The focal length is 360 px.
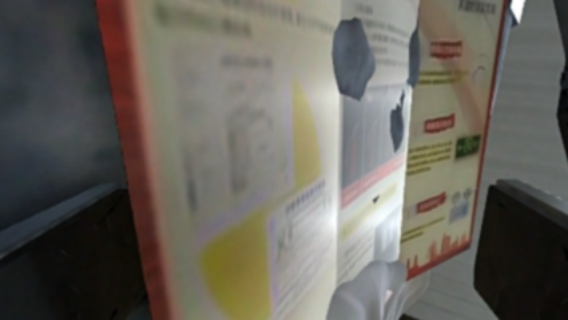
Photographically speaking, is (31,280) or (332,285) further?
(332,285)

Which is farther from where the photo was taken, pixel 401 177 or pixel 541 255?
pixel 401 177

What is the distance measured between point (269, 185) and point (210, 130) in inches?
1.04

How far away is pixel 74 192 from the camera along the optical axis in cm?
7.5

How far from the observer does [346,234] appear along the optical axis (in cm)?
15.3

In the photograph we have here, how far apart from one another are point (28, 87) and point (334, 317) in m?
0.128

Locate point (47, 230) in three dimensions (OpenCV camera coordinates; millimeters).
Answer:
(-34, 11, 54)

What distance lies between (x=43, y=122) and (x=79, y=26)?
1.9cm

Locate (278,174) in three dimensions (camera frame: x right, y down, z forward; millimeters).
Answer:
(-1, 4, 94)

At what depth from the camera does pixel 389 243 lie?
210mm

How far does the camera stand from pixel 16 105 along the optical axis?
0.065 m

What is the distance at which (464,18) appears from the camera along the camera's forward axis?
0.733ft

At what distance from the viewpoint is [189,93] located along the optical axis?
63 millimetres

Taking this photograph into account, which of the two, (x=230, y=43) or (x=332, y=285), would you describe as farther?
(x=332, y=285)

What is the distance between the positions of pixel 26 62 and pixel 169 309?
4.7 cm

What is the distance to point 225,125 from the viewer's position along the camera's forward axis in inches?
2.84

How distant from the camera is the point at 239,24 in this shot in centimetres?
7.5
